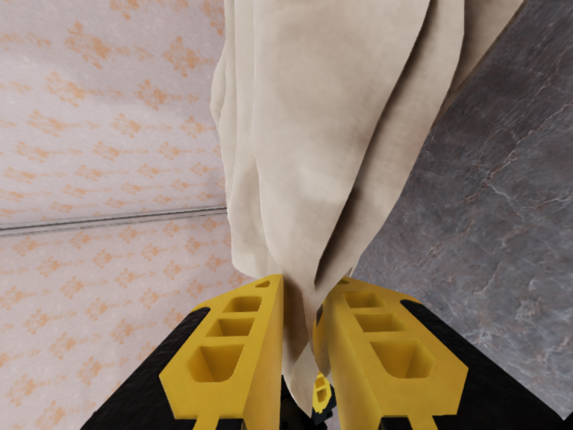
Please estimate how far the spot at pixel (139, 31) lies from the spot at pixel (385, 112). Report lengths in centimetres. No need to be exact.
42 cm.
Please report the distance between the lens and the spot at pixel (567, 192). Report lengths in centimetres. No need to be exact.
13 cm.
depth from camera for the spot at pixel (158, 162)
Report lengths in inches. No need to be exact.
21 in.
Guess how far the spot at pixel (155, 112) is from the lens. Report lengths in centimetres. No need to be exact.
42 cm.
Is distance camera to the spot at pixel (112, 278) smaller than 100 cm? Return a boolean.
True
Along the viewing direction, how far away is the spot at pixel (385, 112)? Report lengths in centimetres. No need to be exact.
6 cm.
